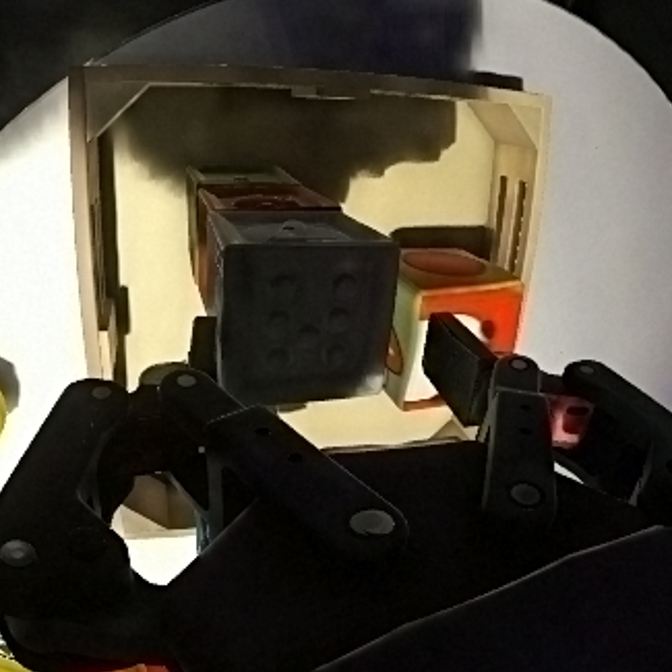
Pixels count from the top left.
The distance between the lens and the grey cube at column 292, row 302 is 0.158 m.
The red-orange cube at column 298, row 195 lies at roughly 0.235 m from the camera.
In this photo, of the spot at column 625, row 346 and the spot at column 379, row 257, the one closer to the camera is the spot at column 379, row 257.
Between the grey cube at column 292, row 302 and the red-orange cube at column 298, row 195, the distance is 0.094 m.
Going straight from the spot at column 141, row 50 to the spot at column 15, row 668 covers 0.613 m.
